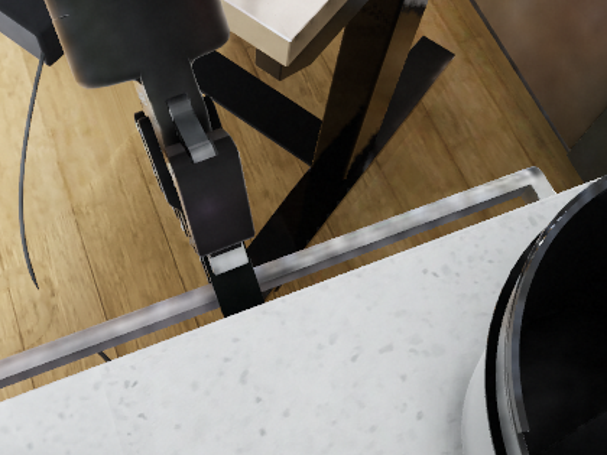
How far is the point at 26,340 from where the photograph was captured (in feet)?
3.860

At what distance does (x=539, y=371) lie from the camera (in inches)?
11.09

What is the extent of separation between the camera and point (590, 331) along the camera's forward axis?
29.0 cm

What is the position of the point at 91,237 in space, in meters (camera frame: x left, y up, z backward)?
(0.369, -0.018, -1.252)

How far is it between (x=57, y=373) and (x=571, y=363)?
3.360 ft

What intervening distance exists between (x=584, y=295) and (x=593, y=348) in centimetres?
2.3

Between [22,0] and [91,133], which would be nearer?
[22,0]

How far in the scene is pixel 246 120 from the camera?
4.073 ft

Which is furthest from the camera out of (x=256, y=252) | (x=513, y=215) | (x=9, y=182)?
(x=9, y=182)

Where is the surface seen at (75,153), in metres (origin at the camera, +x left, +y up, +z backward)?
(0.419, 0.135, -1.311)

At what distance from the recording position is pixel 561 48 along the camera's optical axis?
46.74 inches

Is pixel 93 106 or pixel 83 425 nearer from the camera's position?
pixel 83 425

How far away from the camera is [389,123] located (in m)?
1.262

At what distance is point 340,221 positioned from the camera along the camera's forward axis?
4.277 ft

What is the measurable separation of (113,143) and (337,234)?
0.447 metres

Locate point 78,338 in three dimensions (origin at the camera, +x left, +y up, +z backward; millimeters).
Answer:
(108, -53, -347)

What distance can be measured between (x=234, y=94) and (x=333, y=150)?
0.801ft

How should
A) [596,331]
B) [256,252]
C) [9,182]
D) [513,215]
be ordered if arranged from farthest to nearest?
1. [9,182]
2. [256,252]
3. [513,215]
4. [596,331]

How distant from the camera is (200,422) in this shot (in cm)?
26.9

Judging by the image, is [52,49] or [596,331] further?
[52,49]

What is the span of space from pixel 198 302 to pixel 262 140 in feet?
3.331

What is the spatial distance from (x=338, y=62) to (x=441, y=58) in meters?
0.458

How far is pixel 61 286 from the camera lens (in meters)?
1.215
